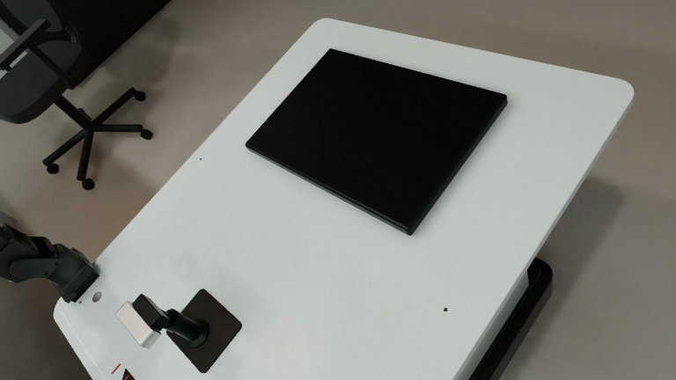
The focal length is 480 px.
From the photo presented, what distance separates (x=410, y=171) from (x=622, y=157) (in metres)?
1.061

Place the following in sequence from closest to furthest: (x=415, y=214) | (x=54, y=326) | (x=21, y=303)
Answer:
(x=415, y=214)
(x=54, y=326)
(x=21, y=303)

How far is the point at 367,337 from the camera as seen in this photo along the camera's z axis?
0.605 metres

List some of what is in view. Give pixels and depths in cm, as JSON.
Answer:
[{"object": "laptop", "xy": [397, 114], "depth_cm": 76.8}]

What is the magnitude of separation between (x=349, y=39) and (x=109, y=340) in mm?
699

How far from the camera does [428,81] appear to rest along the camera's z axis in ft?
2.568

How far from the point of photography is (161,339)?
2.390 feet

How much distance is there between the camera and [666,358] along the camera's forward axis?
111.7 cm

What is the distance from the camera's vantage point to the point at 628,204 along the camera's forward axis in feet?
4.440

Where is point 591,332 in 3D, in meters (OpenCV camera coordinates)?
(0.639, 0.358, 1.204)

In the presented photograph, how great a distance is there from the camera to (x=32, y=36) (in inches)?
73.37

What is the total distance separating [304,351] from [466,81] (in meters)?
0.490

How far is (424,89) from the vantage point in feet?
2.545

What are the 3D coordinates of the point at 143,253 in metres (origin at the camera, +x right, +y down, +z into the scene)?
(-0.346, 0.113, 0.849)

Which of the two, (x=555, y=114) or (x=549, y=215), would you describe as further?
(x=555, y=114)

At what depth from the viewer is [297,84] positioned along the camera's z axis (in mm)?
950

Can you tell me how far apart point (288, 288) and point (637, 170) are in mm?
1201

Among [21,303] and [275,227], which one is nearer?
[275,227]
